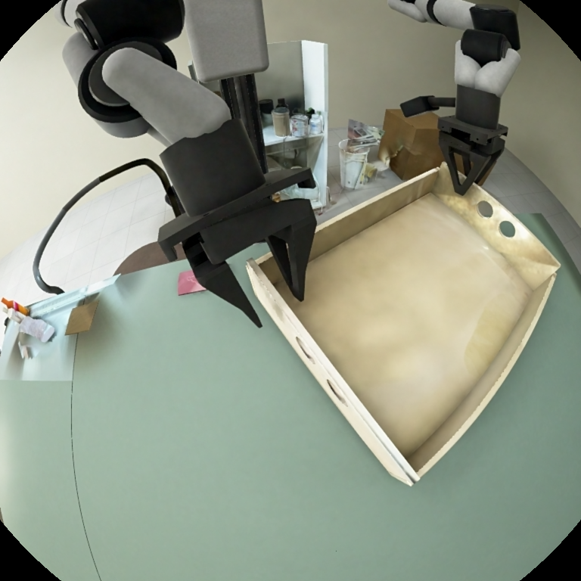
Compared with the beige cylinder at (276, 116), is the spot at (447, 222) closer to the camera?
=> yes
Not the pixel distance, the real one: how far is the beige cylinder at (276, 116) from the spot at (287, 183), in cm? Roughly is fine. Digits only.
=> 102
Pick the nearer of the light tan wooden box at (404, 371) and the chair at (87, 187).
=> light tan wooden box
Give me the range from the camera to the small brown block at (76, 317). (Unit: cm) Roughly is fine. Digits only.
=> 28
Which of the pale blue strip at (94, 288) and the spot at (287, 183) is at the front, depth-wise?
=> spot at (287, 183)
